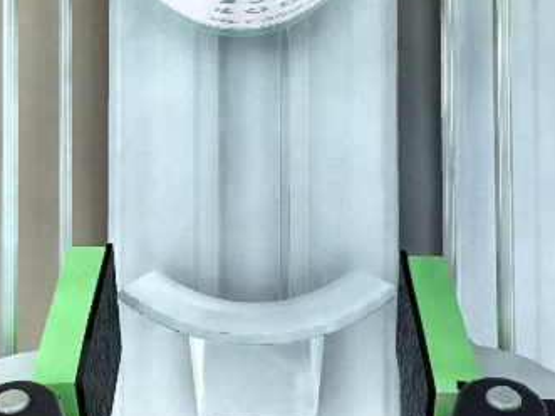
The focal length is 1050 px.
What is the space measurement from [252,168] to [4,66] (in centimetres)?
8.3

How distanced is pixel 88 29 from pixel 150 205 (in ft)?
0.148

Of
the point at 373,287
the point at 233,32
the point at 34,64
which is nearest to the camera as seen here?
the point at 373,287

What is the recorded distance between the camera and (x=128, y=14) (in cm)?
23.2

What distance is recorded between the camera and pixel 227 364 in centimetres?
21.0

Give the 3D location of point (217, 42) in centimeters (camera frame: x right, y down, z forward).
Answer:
(-1.3, -3.7, 23.2)

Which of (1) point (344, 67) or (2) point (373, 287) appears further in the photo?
(1) point (344, 67)

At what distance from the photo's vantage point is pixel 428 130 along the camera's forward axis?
0.241m

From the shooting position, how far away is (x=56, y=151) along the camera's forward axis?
0.792 feet

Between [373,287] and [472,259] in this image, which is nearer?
[373,287]

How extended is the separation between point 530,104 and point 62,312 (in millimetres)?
124

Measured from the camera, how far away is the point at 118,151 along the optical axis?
231 mm

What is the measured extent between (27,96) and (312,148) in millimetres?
68

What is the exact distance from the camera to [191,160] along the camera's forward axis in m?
0.232

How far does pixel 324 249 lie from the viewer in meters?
0.233

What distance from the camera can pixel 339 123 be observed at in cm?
23.3

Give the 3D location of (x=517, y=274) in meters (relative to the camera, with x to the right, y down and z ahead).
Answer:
(0.053, 0.015, 0.234)

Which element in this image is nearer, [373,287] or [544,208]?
[373,287]

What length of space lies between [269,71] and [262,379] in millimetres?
68

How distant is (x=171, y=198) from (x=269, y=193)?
0.85 inches

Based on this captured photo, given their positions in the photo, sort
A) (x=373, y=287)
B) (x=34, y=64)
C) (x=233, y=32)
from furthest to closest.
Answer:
(x=34, y=64)
(x=233, y=32)
(x=373, y=287)

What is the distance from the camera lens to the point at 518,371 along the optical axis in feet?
0.498

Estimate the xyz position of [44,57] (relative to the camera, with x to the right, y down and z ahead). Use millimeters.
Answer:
(-54, -35, 242)
